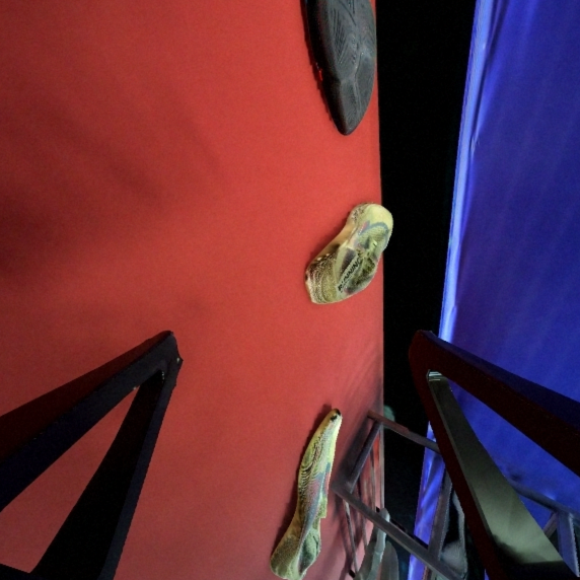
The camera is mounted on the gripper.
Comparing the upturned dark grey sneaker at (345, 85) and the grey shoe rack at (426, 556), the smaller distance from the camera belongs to the upturned dark grey sneaker.
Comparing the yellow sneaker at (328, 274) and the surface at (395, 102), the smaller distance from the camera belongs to the yellow sneaker at (328, 274).
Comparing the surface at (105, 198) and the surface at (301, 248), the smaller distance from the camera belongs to the surface at (105, 198).
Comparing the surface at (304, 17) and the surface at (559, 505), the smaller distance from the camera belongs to the surface at (304, 17).
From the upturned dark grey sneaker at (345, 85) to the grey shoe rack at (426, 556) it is 28.8 inches.
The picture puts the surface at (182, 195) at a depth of 7.0 inches.
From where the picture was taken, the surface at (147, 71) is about 5.9 inches away.
